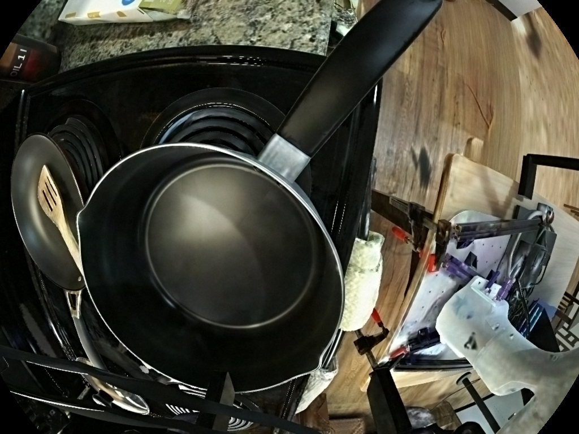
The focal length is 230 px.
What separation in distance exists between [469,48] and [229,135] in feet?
5.932

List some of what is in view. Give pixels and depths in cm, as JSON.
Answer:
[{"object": "dark pot", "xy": [198, 264], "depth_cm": 21.9}, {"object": "wooden utensil", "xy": [46, 192], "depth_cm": 17.8}, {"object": "stove burner coil", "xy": [219, 122], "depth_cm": 19.3}]

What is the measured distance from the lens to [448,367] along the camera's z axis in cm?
44.7

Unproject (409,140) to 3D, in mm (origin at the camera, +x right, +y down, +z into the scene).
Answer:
(650, -413, 1069)

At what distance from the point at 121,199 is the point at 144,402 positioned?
45.1 centimetres

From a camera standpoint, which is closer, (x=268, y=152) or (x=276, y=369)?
(x=268, y=152)

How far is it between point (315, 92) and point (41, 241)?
42.1 centimetres

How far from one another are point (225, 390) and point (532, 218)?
0.738 metres

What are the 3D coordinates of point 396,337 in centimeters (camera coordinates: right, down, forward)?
(24.5, 27.5, 42.9)

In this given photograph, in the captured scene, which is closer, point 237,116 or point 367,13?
point 367,13

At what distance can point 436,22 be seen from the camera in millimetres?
857

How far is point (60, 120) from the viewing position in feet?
0.604

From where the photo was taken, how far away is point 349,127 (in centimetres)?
20.5

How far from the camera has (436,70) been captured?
3.129 feet

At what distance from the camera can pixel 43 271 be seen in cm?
18.7

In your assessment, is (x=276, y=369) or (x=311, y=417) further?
(x=311, y=417)

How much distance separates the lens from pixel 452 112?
1.019m

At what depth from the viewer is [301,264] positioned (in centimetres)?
21.9
